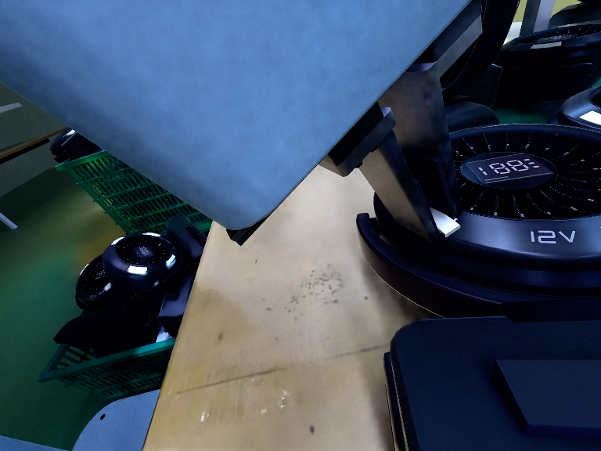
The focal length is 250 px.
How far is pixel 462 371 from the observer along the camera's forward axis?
0.285 ft

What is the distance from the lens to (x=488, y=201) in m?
0.172

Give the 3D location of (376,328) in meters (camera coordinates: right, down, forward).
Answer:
(0.064, 0.086, 0.207)

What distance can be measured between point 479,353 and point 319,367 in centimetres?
13.1

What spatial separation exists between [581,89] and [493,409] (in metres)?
0.661

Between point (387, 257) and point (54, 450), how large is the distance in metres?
0.482

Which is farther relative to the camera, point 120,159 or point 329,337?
point 329,337

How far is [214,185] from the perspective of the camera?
0.065 meters

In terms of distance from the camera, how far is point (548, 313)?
105 mm

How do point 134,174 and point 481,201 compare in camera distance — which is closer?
point 481,201

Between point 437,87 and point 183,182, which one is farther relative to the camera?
point 437,87

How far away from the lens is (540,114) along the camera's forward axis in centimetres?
45.2

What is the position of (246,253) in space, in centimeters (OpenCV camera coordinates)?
(-7.2, 3.7, 32.8)

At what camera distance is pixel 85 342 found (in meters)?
0.704

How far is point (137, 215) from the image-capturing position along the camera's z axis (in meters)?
1.036

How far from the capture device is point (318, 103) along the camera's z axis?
0.218ft

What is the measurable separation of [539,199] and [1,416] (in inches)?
76.39
